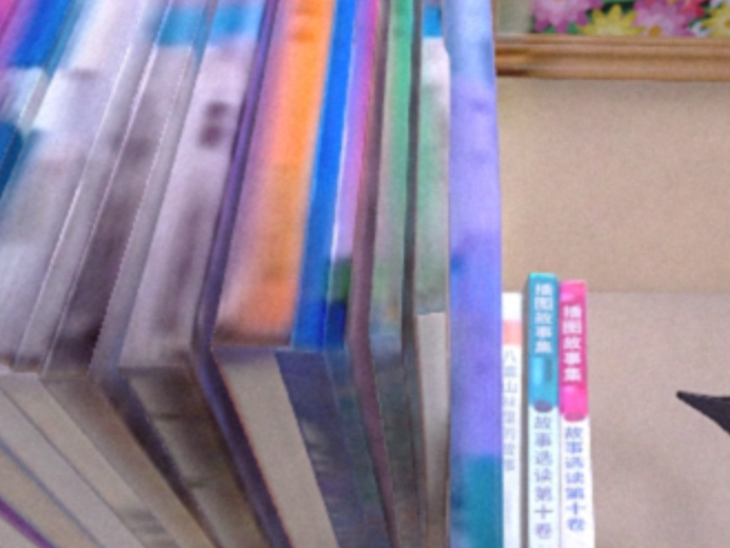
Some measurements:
In this image, the depth of the language textbook at <431, 247> is roughly 0.19 m.
Comparing the spot at pixel <673, 234> with the spot at pixel <347, 189>, the object at greater depth is the spot at pixel <673, 234>.
The distance from the spot at pixel <673, 234> to the stacked textbook at <251, 367> is 1.13 m.
As the crow flies, the language textbook at <431, 247> to the spot at pixel <72, 389> is 0.08 m.
The camera's distance to the stacked textbook at <251, 367> comes out to 0.18 m.
